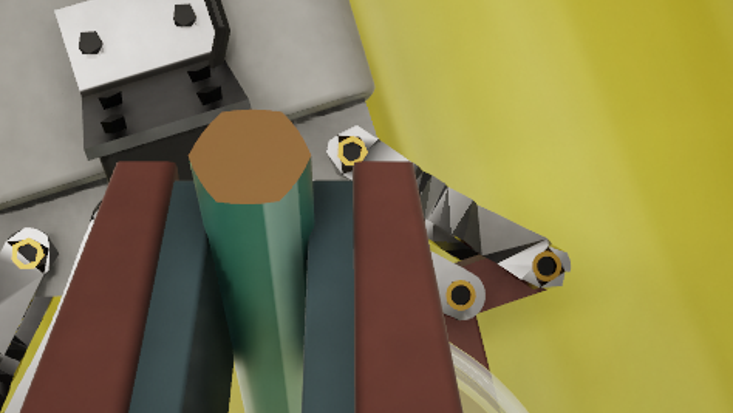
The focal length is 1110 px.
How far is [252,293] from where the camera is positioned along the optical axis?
0.249 ft

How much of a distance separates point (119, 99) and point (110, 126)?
17 mm

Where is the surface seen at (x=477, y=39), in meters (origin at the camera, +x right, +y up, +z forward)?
(0.036, 0.055, 0.367)

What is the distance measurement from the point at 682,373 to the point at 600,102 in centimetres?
9.0

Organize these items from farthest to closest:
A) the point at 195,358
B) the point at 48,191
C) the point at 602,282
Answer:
the point at 602,282, the point at 48,191, the point at 195,358

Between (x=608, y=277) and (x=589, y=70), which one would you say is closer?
(x=608, y=277)

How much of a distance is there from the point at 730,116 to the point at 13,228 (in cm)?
23.6

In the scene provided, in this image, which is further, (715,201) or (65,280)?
(715,201)

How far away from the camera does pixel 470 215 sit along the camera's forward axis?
222mm

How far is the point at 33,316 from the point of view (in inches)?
9.32

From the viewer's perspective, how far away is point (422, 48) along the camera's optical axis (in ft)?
1.20

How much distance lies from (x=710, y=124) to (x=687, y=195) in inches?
1.05

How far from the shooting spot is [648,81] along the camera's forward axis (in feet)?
1.19

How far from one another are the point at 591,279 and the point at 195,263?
0.905ft

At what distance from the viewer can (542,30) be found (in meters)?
0.37

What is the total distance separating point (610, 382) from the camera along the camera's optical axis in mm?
324

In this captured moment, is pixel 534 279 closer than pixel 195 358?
No

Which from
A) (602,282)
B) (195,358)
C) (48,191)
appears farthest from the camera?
(602,282)

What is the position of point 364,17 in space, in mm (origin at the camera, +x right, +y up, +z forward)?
(-1, 63, 370)

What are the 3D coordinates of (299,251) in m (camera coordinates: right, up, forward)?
(-0.004, -0.003, 0.074)

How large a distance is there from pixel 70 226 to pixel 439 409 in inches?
6.53

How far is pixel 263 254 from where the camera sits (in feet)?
0.23

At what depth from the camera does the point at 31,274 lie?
21.0 centimetres
